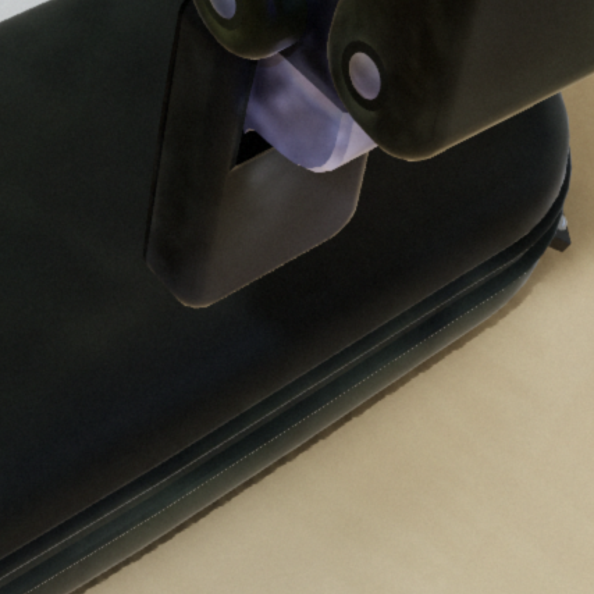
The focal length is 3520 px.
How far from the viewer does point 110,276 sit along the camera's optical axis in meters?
0.40

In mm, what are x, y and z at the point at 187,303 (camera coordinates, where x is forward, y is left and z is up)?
(329, 10, -1)

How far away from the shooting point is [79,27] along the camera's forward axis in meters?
0.43

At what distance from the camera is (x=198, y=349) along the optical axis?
40.2cm

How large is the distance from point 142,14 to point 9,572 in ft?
0.26

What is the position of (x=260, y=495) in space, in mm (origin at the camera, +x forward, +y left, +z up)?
(434, 4, -25)

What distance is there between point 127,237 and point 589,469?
0.07 meters

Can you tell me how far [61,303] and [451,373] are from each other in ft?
0.23

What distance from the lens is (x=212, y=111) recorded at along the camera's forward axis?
30.9 centimetres

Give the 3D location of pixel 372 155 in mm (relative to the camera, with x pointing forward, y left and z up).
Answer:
(422, -9, 17)

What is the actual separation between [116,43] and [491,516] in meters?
0.07

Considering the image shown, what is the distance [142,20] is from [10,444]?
0.07 metres

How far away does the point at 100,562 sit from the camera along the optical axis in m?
0.41

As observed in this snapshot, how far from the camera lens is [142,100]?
16.68 inches

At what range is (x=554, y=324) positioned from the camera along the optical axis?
458 millimetres

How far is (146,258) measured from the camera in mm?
330

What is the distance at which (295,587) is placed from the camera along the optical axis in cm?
42.5
